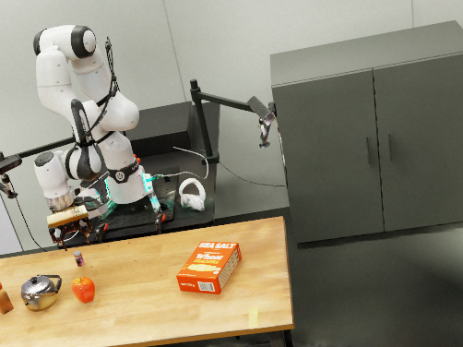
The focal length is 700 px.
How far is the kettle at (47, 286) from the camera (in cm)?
227.9
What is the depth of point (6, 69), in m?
3.670
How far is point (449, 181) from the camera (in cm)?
335.6
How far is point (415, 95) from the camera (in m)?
3.137
